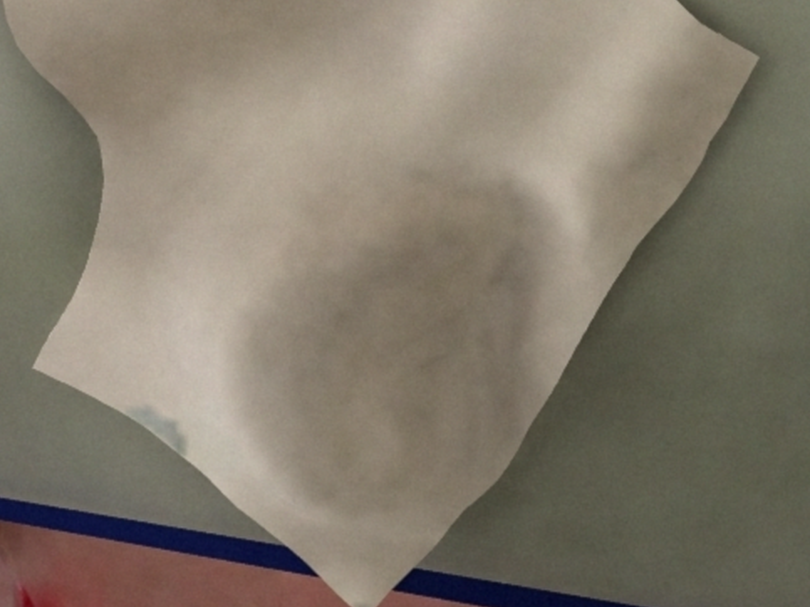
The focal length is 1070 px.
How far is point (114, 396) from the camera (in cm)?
11.8
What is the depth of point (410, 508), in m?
0.121
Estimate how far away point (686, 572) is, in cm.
12.9
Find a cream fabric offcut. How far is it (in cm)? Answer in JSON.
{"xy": [378, 5], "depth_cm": 9.8}
